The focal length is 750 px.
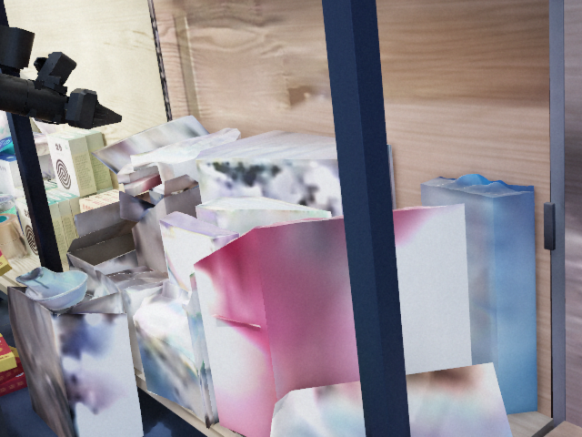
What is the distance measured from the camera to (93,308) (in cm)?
112.9

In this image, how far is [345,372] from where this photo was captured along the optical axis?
937 mm

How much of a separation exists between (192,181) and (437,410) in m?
0.544

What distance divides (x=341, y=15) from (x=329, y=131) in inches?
21.85

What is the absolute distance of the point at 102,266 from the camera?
1260 millimetres

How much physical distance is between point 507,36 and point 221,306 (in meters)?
0.476

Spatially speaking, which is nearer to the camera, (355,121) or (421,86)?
(355,121)

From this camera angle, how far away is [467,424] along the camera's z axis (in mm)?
740

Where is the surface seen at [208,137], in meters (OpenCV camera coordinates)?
(-0.146, -0.142, 1.323)

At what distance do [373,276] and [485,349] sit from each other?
0.372 meters

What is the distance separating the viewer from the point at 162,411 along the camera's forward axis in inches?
51.00

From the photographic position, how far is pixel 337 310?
911 mm

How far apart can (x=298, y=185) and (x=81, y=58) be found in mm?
954

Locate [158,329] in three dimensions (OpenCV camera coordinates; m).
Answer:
(-0.193, 0.161, 1.090)

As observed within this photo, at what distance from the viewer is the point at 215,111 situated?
1.396 meters

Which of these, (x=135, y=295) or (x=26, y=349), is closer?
(x=135, y=295)

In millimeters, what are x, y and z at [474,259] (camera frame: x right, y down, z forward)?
(231, 52, 944)

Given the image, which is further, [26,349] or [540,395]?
[26,349]

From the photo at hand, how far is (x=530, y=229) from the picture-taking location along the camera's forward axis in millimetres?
907

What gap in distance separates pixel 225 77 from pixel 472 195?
0.588m

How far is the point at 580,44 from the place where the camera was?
79.9cm

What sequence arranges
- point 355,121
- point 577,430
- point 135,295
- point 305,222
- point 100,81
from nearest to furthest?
point 355,121
point 305,222
point 577,430
point 135,295
point 100,81

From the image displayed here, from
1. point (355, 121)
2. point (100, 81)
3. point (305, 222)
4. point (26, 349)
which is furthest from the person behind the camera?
point (100, 81)
